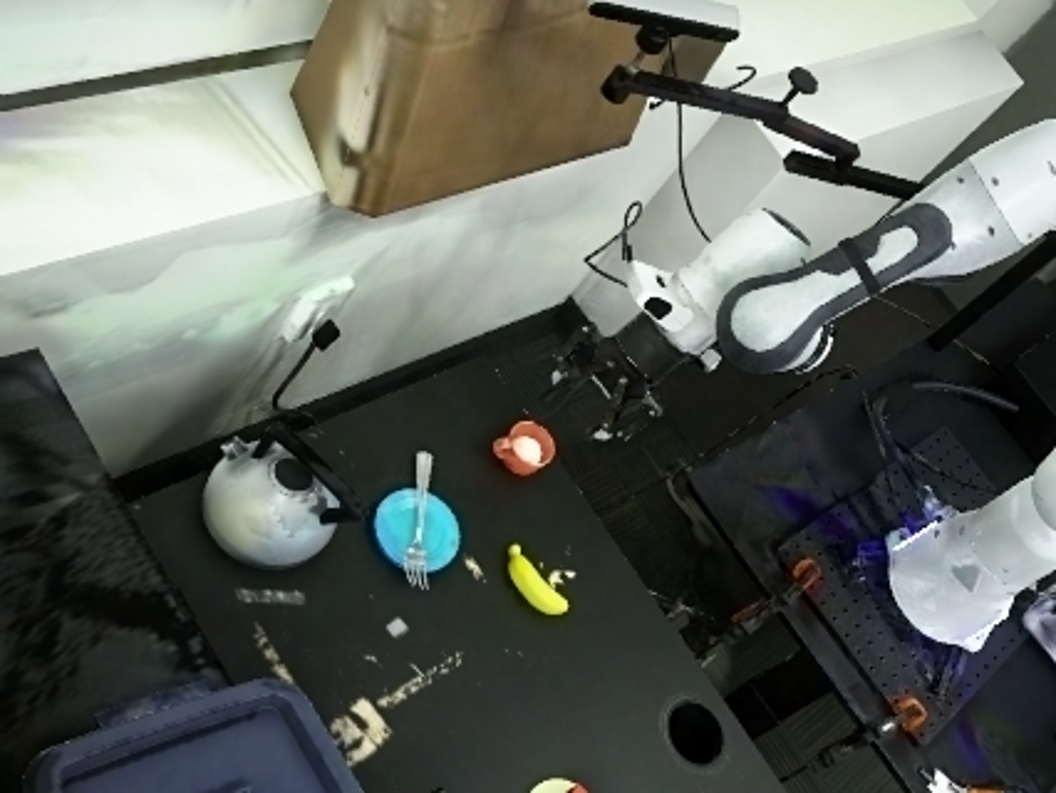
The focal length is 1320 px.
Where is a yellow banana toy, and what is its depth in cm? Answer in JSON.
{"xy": [531, 581], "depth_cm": 148.2}
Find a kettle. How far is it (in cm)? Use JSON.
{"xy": [261, 494], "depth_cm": 130.7}
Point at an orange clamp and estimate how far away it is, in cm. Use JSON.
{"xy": [908, 712], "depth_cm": 163.6}
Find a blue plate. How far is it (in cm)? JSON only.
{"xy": [387, 529], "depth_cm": 144.1}
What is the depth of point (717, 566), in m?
2.666
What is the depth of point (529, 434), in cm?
159.5
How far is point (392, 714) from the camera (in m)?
1.346
